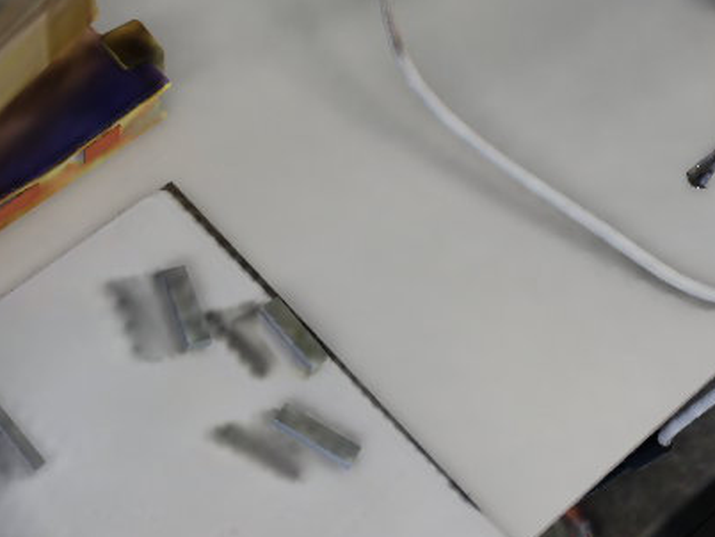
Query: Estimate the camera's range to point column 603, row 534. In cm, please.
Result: 152.1
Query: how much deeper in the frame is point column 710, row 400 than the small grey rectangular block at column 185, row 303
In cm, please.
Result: 17.4
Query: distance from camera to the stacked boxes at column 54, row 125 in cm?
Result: 61.7
